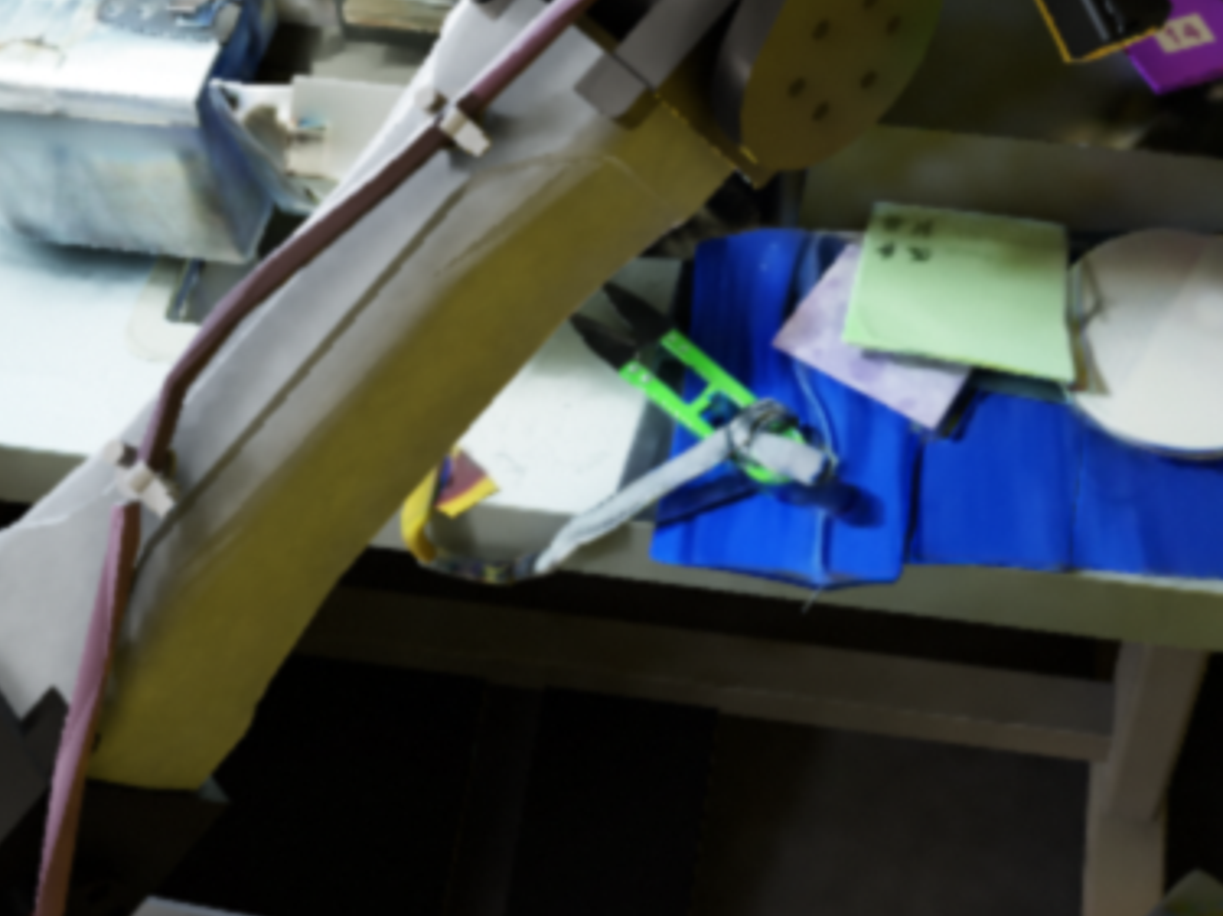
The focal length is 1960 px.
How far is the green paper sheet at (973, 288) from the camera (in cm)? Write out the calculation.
Actual span ≈ 7.5 cm
Opposite edges: (858, 268), (1065, 304)
Span in pixels = √((1065 - 858)² + (304 - 268)²) = 210 px
Depth = focal length × actual span / span in pixels = 1960 × 7.5 / 210 = 70.0 cm
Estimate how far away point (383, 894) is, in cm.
127.7
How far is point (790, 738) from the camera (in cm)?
139.2
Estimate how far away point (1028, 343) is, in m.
0.682
